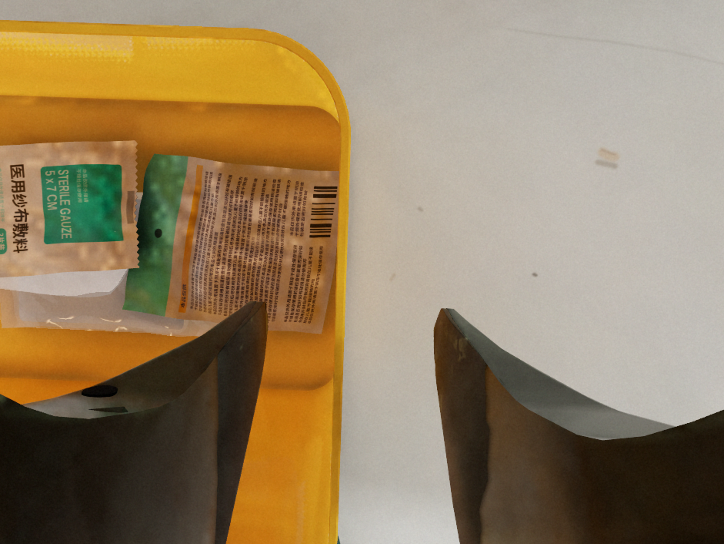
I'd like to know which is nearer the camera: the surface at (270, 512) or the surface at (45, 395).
the surface at (270, 512)
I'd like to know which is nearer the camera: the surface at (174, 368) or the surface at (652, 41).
the surface at (174, 368)
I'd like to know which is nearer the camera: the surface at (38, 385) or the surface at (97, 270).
the surface at (97, 270)
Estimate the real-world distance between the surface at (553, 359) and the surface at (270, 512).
164 millimetres
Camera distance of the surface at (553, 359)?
261 millimetres
